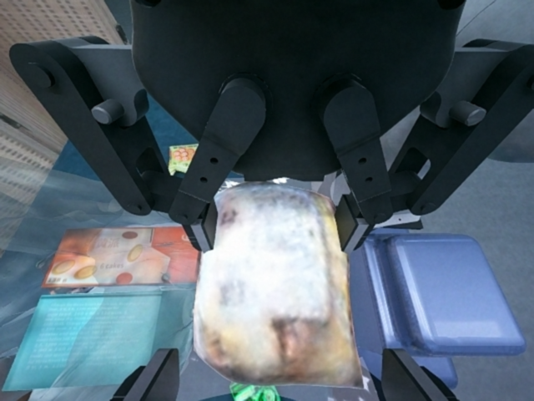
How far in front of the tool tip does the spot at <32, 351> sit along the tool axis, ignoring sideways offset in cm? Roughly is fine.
15 centimeters
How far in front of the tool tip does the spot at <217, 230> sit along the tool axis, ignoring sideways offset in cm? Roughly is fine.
3 centimeters
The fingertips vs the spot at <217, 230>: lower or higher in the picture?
Lower
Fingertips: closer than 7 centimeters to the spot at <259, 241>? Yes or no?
Yes
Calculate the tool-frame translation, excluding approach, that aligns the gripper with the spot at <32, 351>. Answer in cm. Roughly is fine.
Left: 31 centimeters / down: 13 centimeters
